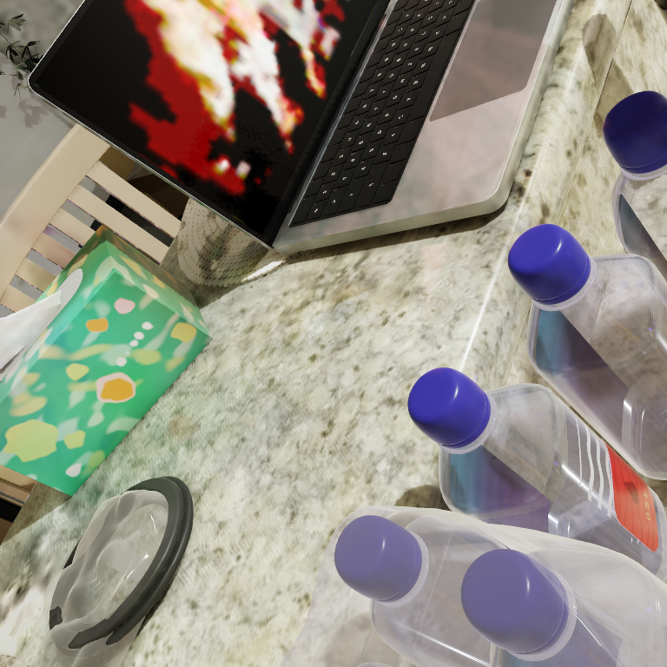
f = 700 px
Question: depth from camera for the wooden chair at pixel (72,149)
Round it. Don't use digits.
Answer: one hundred two centimetres

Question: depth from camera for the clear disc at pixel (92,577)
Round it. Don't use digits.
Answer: forty-eight centimetres

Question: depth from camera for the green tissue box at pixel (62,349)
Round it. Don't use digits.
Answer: fifty-four centimetres

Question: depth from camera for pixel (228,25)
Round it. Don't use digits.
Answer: fifty-eight centimetres

